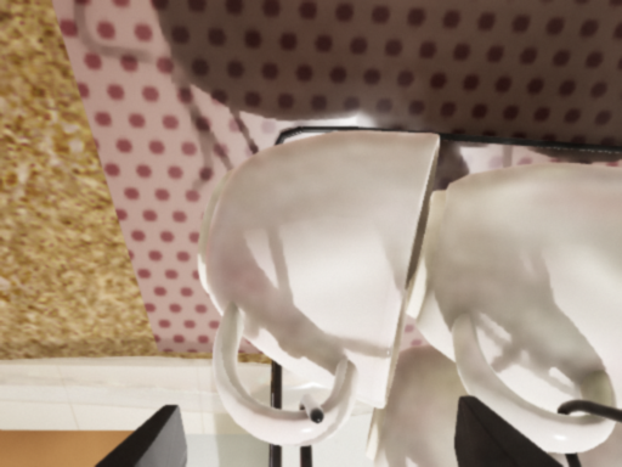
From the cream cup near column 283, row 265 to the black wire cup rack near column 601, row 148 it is 18.9 cm.
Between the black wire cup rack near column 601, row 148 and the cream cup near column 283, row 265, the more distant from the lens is the black wire cup rack.
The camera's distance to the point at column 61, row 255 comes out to 26.5 cm.
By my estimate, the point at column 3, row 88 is 21.4 cm from the camera.
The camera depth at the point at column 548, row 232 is 13.3 cm.
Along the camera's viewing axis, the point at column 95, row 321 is 29.3 cm out.
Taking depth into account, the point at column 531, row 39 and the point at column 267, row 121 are 11.5 cm apart.
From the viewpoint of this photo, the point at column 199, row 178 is 24.1 cm away.
